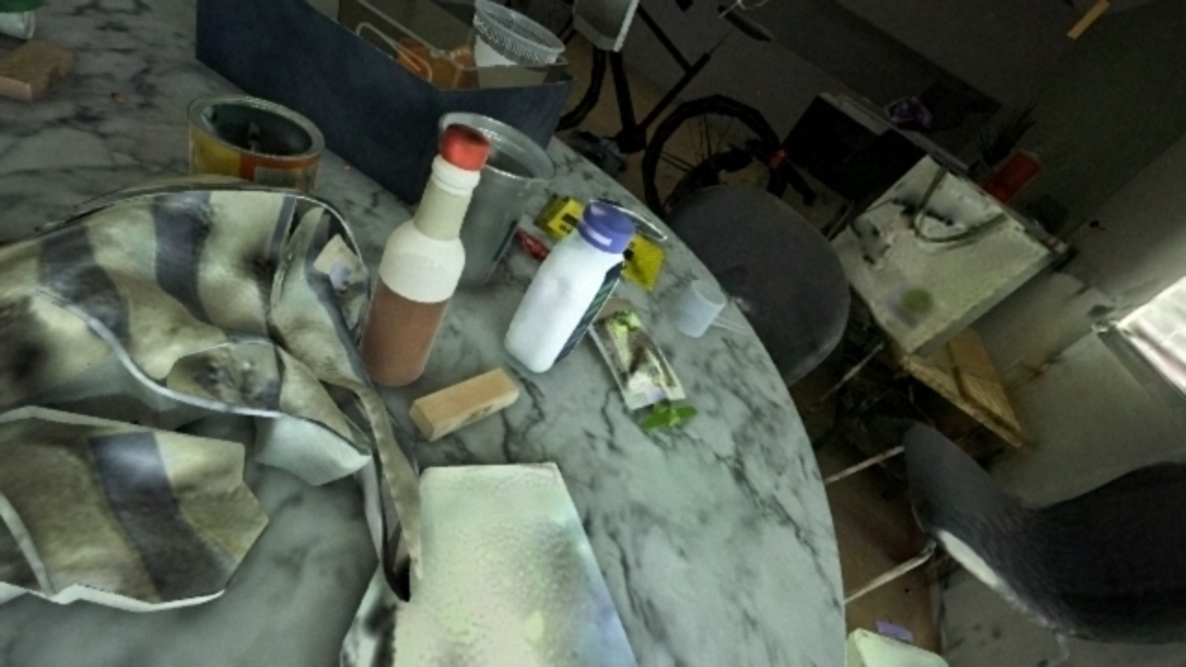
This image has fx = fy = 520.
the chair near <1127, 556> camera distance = 1.080 metres.
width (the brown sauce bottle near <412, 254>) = 0.043 metres.
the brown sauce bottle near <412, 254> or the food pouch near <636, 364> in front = The brown sauce bottle.
